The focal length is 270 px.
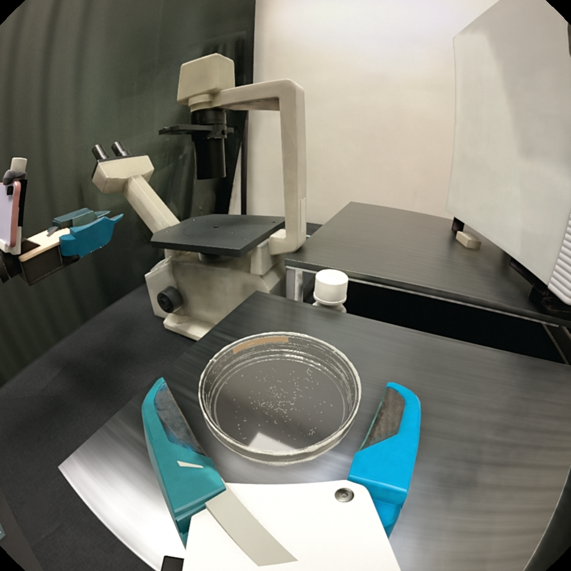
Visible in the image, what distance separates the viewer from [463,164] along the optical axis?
42.9 cm

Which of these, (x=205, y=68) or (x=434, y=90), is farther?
(x=434, y=90)

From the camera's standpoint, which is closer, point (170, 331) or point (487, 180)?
point (487, 180)

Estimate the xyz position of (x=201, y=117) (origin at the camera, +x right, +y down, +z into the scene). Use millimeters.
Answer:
(-119, -238, 312)

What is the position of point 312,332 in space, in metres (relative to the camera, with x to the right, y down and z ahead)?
(0.024, 0.042, 0.237)

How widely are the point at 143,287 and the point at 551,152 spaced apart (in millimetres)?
830

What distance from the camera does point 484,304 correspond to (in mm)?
257

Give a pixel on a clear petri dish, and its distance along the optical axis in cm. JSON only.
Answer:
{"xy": [285, 405], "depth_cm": 14.0}

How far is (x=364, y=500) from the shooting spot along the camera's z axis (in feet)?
0.242

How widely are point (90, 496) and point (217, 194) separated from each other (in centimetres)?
121.7

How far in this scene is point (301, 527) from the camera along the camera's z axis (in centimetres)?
6.4

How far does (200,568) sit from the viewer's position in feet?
0.147

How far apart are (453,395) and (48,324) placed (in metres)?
1.431

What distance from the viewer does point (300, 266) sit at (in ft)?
1.121

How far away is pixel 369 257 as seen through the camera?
14.04 inches

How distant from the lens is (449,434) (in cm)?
13.3

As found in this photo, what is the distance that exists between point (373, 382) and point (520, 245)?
296 millimetres

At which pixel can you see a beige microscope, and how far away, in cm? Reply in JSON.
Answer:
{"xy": [204, 278], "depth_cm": 41.2}
